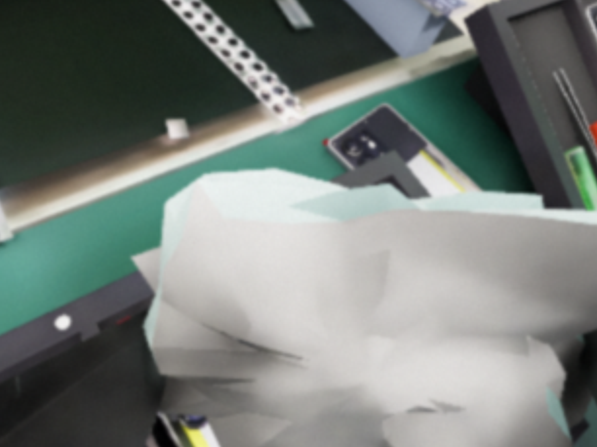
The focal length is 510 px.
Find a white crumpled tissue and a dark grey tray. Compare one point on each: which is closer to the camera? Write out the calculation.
White crumpled tissue: pixel (354, 297), depth ≈ 8.9 cm
Dark grey tray: pixel (506, 36), depth ≈ 37.6 cm
Compare the depths: 8.9 < 37.6
Closer: white crumpled tissue
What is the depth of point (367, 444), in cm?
10.5
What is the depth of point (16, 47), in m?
0.354
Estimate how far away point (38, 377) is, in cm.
7.3
